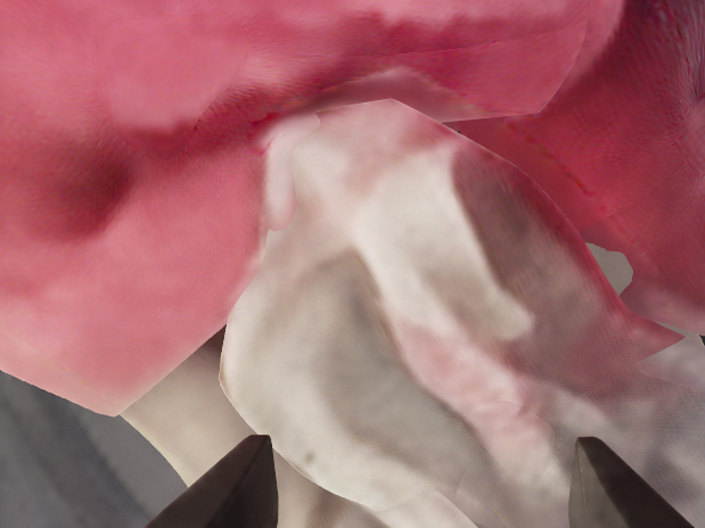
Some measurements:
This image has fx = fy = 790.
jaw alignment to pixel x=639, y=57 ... 3.1 centimetres to the right / 4.9 centimetres up
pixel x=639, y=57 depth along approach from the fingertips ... 3.2 centimetres
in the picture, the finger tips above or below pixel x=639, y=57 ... below
